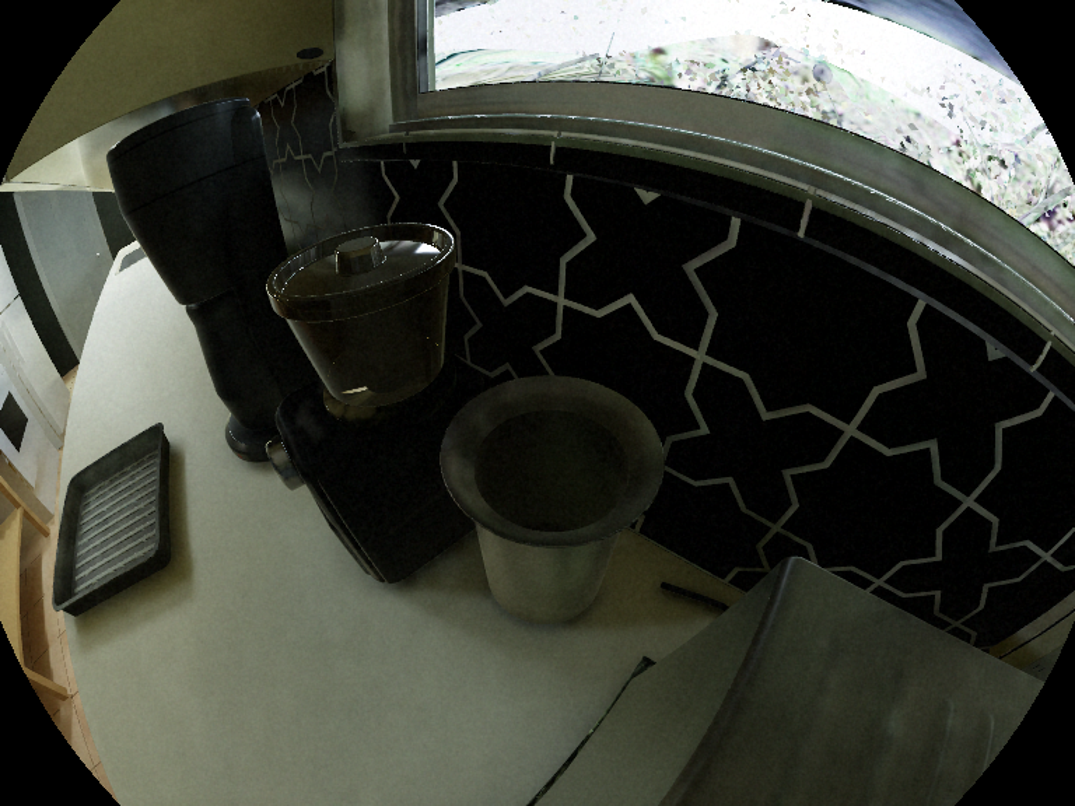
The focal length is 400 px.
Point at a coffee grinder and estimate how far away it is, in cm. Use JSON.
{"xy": [363, 314], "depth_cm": 18.4}
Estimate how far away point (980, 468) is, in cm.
12.9
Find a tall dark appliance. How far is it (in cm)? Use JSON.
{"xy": [230, 360], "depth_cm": 35.8}
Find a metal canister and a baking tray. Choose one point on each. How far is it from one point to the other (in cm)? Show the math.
Metal canister: at (588, 477), depth ≈ 30.9 cm
Baking tray: at (121, 538), depth ≈ 30.5 cm
Difference in the image plane ≈ 61.6 cm
Depth difference = 30.9 - 30.5 = 0.4 cm
Distance = √(difference in the image plane² + depth difference²) = √(61.6² + 0.4²) = 61.6 cm
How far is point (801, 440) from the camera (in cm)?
21.5
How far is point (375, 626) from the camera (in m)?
0.300
